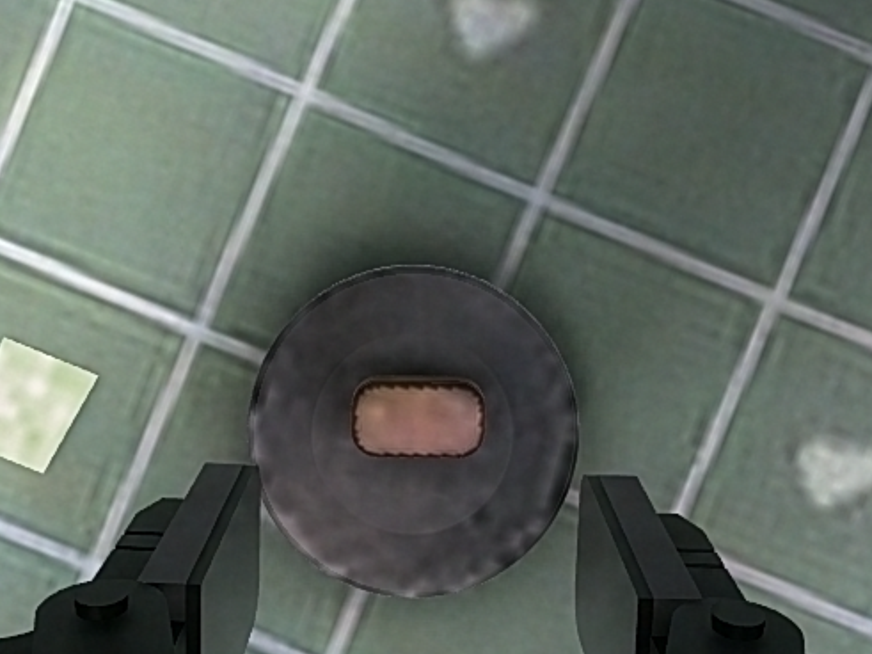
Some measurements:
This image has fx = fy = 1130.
The teapot lid located at 366,390 lies roughly 0.05 m from the fingertips.
The tea bag tag located at 31,404 is at a depth of 0.22 m.
Right now, the surface at 288,164 is 0.09 m from the gripper tips.
To line the gripper up with the tea bag tag located at 31,404, it needs to move 0.07 m left.
